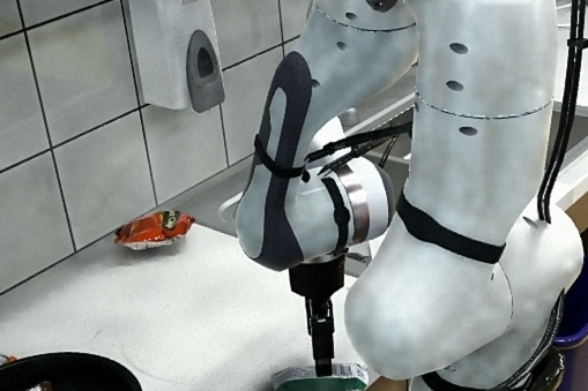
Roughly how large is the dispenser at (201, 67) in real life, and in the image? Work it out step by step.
Real size ~ 14.0 cm
Edge pixels: (195, 30), (209, 108)
Size in the image = sqrt((209 - 195)**2 + (108 - 30)**2) = 79 px
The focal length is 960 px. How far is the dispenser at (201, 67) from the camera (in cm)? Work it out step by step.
Depth = focal length * real size / size in the image = 960 * 14.0 / 79 = 170.1 cm
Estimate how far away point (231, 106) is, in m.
1.92
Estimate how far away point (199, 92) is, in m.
1.68
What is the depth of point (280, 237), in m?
1.01
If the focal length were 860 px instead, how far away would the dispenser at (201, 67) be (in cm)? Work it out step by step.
Depth = focal length * real size / size in the image = 860 * 14.0 / 79 = 152.4 cm
